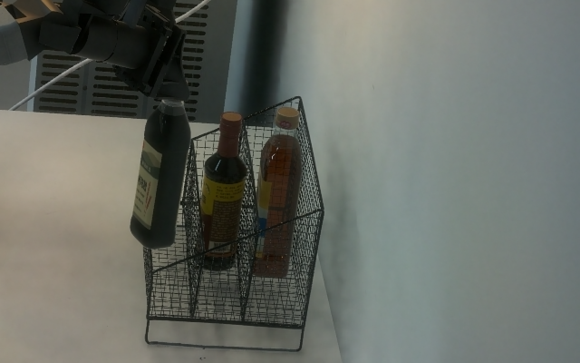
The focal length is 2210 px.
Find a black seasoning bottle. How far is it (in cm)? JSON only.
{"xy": [160, 142], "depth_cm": 297.3}
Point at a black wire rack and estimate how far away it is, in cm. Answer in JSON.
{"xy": [148, 279], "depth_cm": 318.0}
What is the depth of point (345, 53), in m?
3.333
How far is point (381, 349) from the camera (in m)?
2.913
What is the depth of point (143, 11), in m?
2.910
